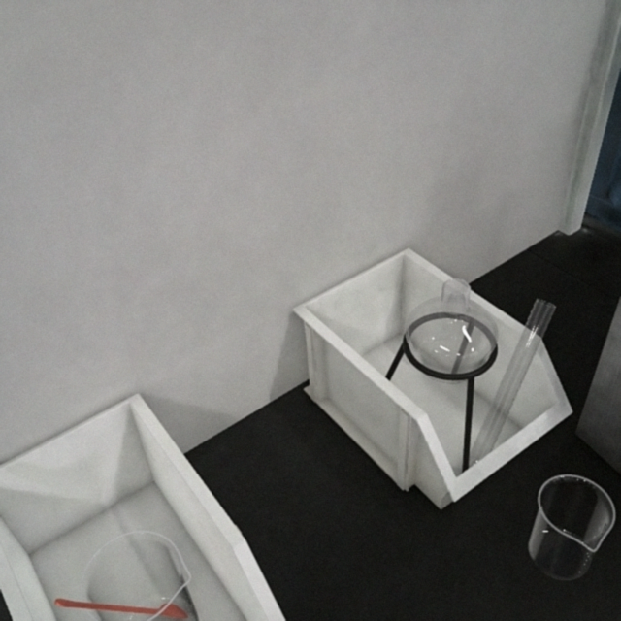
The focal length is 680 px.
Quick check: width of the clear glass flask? about 7.1 cm
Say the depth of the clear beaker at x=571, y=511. about 56.3 cm
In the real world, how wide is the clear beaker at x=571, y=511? about 5.0 cm
